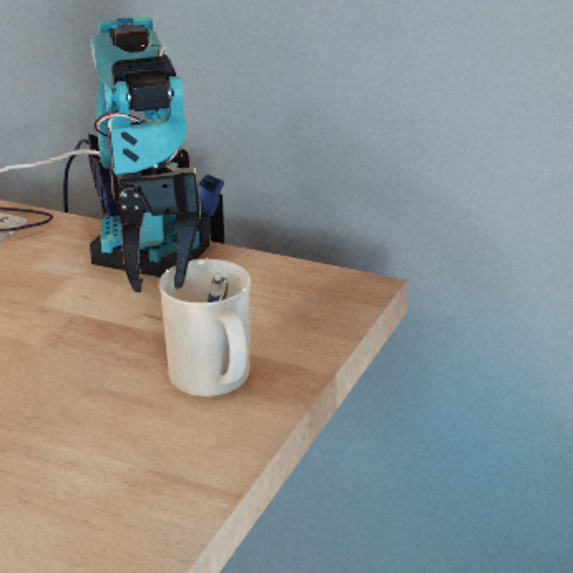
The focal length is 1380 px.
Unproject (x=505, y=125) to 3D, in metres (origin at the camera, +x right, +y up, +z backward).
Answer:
(0.219, 0.161, -1.386)

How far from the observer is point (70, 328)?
1.31 m

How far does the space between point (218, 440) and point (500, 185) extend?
1.476 ft

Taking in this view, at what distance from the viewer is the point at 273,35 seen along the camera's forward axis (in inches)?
56.93

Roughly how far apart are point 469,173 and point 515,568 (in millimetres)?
500

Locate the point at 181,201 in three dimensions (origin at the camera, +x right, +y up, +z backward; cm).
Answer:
(-8.7, 7.0, -114.4)

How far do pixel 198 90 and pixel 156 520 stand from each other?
603 mm

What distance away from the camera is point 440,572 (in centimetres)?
169.1

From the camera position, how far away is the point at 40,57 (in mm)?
1584

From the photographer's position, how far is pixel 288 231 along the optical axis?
5.097 ft

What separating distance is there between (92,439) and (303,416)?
0.18 m

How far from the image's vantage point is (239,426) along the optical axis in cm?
116.6

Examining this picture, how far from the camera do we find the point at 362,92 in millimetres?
1434

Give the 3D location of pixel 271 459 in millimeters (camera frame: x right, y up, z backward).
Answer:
(-12, -140, -1126)

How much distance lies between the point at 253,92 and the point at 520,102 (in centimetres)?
29.4

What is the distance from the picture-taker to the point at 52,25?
1.56 meters

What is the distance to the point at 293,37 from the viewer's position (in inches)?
56.59
